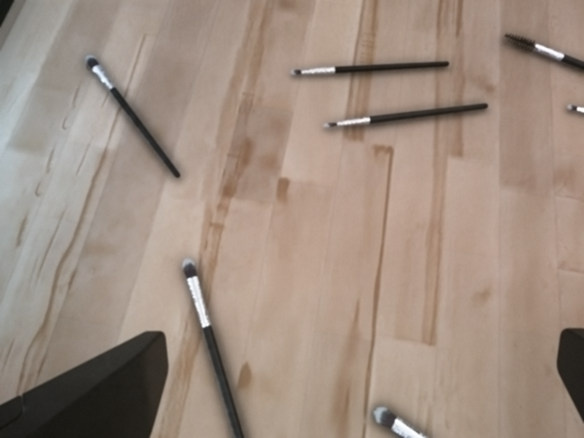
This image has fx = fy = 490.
1. What is the two-direction offset between the gripper axis and the thin makeup brush at <395, 67>, in centimetres? Return JSON. Positive means right and down.
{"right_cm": 6.6, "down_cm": -7.2}
2. How big is the sideways gap from the hand to the makeup brush at <573, 62>, and which way, in centimetres? Return JSON. Positive means right.
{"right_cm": 22.5}
3. Is the makeup brush at <573, 62> higher or lower than the gripper's aim point in the wrist camera, and by what distance, in centimetres? Return JSON. Count down as positive.
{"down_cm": -7.6}
